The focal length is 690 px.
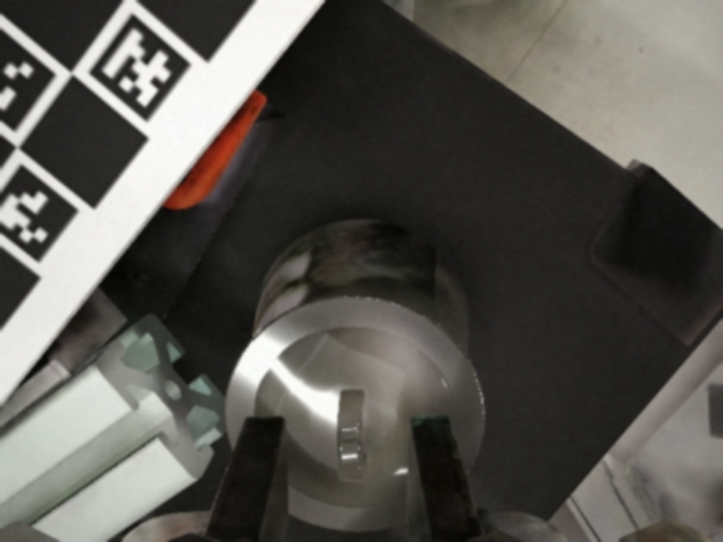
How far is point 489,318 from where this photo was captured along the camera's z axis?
213mm

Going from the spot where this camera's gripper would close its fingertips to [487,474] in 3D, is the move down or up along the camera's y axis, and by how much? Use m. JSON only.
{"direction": "down", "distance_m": 0.031}

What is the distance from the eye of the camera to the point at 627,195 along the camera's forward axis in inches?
7.86

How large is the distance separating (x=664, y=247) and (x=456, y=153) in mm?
67

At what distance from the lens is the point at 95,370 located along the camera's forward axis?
0.543 feet

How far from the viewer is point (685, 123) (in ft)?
3.085

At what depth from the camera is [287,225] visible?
208mm

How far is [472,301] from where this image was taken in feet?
0.694

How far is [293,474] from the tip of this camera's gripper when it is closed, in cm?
2.8

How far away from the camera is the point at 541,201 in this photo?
0.203 m

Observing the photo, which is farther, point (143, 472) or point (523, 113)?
point (523, 113)

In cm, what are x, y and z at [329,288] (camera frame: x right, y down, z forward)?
(-0.7, 0.4, 15.6)

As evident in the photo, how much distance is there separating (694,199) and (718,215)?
0.042 metres

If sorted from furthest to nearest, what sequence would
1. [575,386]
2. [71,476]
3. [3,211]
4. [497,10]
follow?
1. [497,10]
2. [575,386]
3. [71,476]
4. [3,211]

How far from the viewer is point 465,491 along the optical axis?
98 millimetres

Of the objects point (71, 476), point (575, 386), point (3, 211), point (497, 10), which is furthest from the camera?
point (497, 10)

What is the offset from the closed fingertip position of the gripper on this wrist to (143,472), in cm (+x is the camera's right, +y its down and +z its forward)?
(-5.2, 1.4, 4.5)

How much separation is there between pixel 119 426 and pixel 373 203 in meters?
0.094

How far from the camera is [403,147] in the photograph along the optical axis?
0.200 metres

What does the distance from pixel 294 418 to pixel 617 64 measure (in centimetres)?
91.2

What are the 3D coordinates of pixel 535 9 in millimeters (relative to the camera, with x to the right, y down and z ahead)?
(230, -346, 913)

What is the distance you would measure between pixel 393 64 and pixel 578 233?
0.240ft

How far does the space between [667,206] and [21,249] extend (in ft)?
0.560

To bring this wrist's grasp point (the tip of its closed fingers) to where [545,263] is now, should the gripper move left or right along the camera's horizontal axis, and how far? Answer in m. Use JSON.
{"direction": "right", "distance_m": 0.057}

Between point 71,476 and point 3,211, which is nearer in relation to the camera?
point 3,211

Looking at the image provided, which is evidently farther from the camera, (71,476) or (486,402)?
(486,402)

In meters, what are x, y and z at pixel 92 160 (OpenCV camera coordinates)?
(-0.058, -0.024, 0.149)
